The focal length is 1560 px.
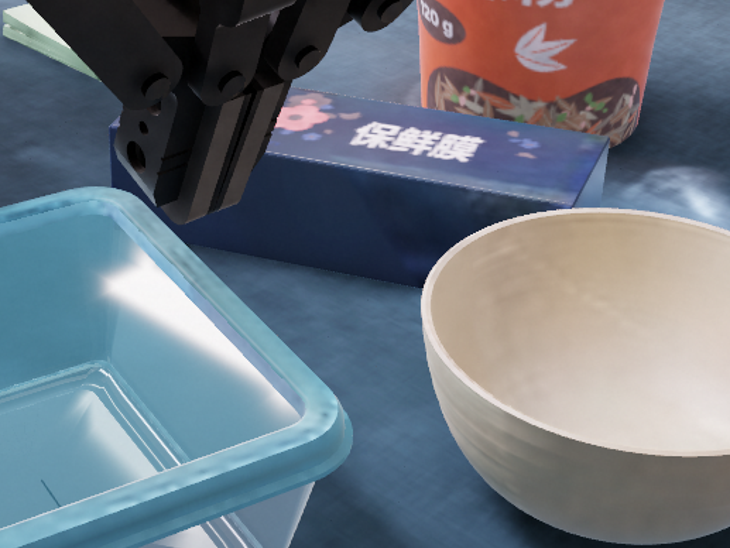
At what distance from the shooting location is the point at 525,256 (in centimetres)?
47.0

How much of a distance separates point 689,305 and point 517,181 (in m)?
0.073

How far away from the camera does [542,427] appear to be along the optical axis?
382 millimetres

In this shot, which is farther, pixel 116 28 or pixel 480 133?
pixel 480 133

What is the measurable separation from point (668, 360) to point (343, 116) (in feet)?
0.482

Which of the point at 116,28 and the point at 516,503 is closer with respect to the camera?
the point at 116,28

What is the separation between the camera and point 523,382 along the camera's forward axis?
0.469 meters

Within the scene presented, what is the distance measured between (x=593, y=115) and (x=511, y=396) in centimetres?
18.0

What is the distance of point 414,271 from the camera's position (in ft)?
1.738

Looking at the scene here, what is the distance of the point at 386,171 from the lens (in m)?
0.514

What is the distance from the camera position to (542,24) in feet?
1.899

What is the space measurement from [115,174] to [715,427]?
22.2 centimetres

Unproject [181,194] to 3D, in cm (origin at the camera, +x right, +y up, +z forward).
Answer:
(-3.6, 1.6, 30.2)

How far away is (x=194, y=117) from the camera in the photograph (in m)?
0.285

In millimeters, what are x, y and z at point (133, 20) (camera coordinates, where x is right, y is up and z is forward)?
(-36, 40, 241)

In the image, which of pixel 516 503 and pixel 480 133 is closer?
pixel 516 503

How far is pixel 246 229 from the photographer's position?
54.0 centimetres
